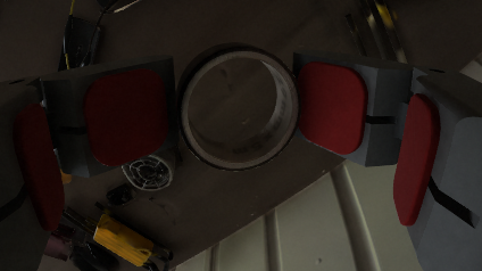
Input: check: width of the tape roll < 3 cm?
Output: no
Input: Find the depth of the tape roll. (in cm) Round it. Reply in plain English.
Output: Roughly 13 cm.
